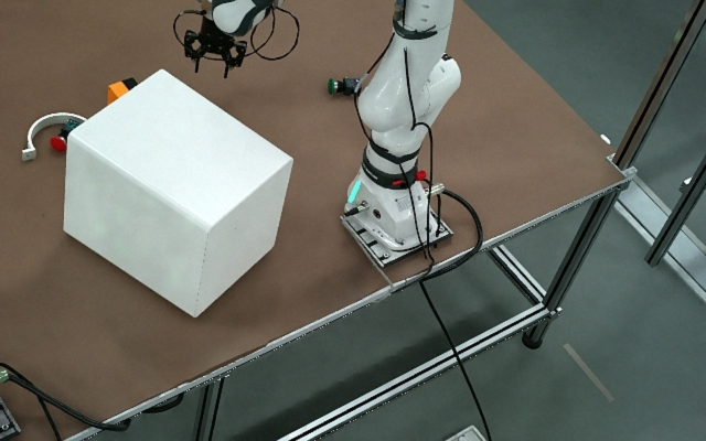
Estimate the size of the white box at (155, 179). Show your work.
Real span ≈ 47.9 cm
Edges: (78, 126), (265, 254)
Span in the image = √((265 − 78)² + (254 − 126)²) = 227 px
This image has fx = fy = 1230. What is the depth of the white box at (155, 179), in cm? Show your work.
Depth = focal length × real span / span in the image = 1230 × 47.9 / 227 = 259.5 cm
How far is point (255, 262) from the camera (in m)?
2.620
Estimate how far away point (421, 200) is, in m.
2.710
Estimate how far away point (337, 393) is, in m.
3.387
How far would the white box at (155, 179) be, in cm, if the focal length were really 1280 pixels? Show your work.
Depth = focal length × real span / span in the image = 1280 × 47.9 / 227 = 270.1 cm
